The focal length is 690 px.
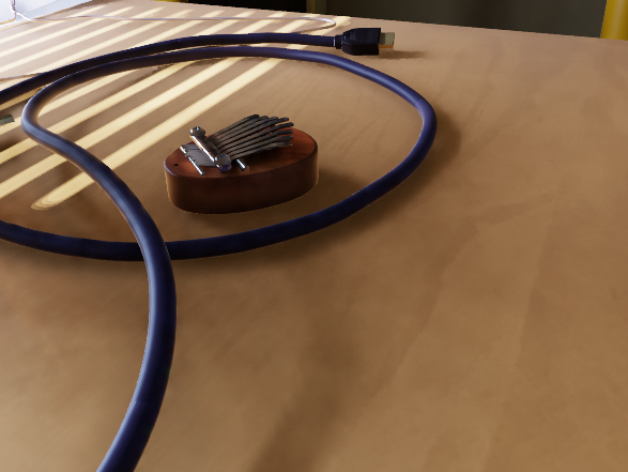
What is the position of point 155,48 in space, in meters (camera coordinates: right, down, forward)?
(-0.109, -0.129, 0.471)

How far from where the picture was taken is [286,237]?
265mm

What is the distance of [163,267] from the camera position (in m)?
0.20

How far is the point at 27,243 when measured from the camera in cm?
26.4

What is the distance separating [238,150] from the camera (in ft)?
0.96

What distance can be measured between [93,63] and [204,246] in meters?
0.25

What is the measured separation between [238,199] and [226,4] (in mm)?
1553

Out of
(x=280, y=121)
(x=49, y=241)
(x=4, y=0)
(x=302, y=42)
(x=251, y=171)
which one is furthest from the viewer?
(x=4, y=0)

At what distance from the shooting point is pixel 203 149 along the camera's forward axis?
0.29 m

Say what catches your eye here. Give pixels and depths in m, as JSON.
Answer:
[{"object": "thin pale wire", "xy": [101, 16], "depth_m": 0.559}, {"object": "coiled cable", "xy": [141, 402], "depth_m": 0.166}]

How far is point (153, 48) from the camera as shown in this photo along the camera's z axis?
47.1 cm

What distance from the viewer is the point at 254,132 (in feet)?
1.00

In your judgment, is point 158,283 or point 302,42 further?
point 302,42

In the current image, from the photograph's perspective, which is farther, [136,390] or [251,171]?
[251,171]

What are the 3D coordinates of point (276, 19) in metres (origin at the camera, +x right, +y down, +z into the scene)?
(-0.030, -0.176, 0.556)

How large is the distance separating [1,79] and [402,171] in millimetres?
285

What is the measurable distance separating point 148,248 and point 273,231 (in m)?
0.07

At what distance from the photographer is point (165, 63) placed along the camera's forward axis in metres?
0.46
